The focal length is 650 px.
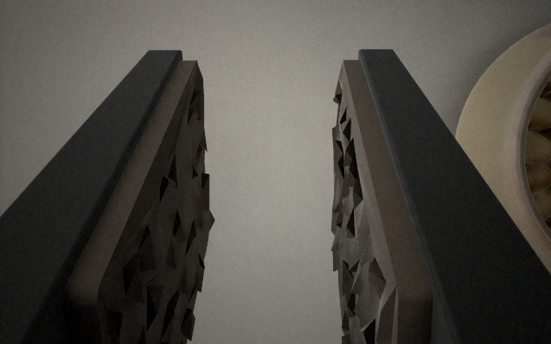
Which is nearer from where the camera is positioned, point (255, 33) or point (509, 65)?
point (509, 65)

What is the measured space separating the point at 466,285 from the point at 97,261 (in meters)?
0.022

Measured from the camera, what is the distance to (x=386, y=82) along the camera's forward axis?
0.066 metres

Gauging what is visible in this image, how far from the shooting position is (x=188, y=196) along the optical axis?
0.222 ft

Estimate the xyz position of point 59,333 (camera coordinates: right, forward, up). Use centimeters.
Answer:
(-1.2, 3.6, -0.9)

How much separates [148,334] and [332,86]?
17.1 centimetres

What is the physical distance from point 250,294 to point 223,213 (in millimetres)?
29

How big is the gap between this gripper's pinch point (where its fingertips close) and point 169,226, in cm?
2.9

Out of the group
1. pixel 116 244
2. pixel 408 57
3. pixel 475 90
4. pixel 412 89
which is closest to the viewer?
pixel 116 244

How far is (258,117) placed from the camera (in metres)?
0.216

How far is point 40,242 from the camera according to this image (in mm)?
40

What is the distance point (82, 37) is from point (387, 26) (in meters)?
0.105

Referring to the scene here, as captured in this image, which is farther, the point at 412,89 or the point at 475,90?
the point at 475,90

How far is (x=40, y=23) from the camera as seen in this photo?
227mm

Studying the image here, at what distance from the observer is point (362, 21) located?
8.34 inches

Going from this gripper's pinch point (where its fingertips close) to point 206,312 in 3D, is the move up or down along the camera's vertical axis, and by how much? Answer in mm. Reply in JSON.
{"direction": "down", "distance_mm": 50}

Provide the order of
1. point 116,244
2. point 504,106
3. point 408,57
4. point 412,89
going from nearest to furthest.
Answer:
point 116,244 → point 412,89 → point 504,106 → point 408,57

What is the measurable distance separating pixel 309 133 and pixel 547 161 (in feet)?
0.241

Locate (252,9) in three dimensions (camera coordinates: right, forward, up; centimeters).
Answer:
(-0.8, 21.7, 5.5)

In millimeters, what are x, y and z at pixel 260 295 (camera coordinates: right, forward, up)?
(-5, 216, -41)

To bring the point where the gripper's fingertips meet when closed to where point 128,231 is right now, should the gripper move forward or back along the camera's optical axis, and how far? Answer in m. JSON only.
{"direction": "back", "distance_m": 0.039}

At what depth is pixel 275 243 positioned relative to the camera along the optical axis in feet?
0.706

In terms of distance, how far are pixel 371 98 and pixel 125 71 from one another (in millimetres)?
173

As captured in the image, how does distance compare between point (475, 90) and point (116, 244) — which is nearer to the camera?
point (116, 244)

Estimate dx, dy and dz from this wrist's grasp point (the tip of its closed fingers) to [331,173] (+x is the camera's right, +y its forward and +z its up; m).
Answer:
(0.019, 0.131, -0.003)

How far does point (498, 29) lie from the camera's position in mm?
206

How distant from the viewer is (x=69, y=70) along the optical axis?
0.226 m
